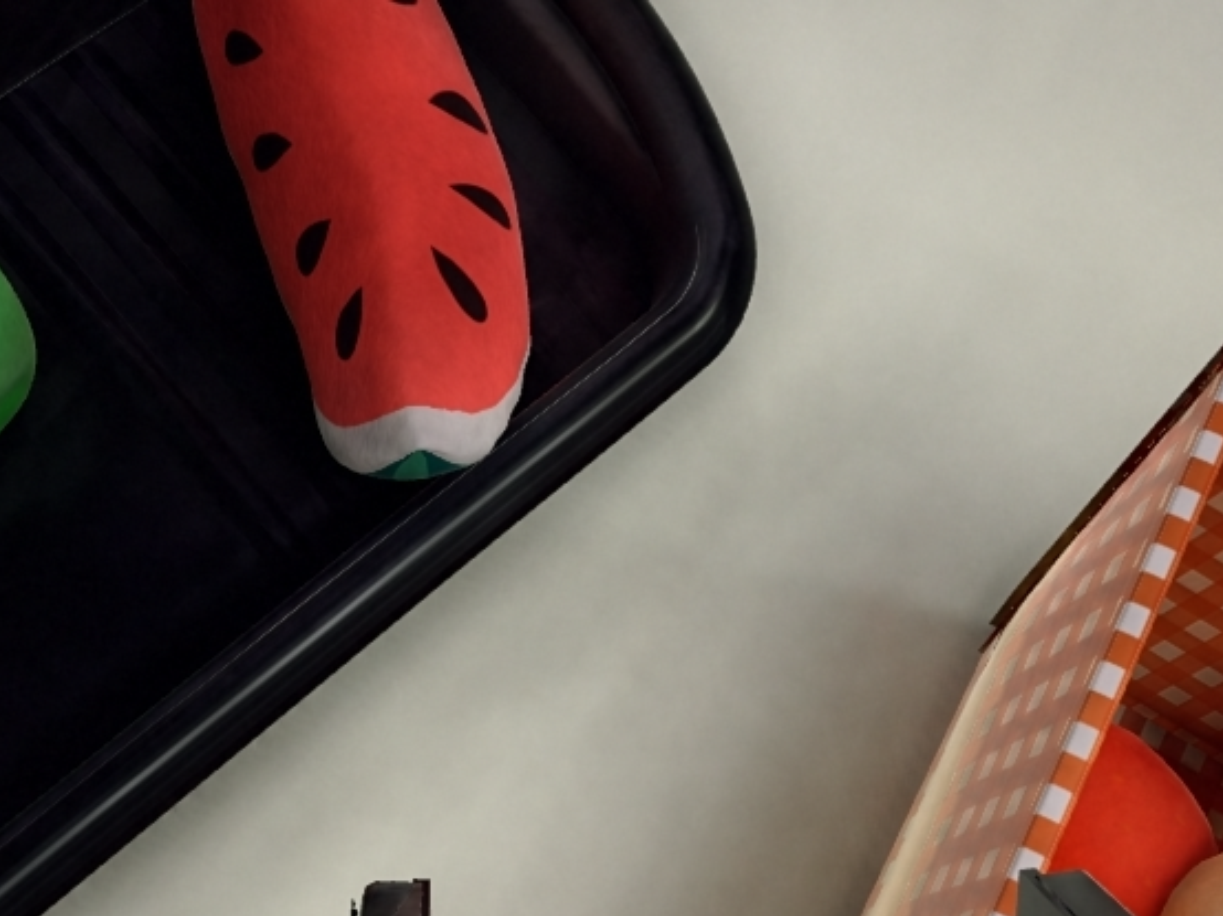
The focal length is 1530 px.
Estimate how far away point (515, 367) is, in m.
0.29
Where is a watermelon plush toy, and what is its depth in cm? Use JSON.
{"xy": [349, 82], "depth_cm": 28.1}
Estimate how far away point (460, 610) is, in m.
0.32
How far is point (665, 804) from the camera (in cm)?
31.8
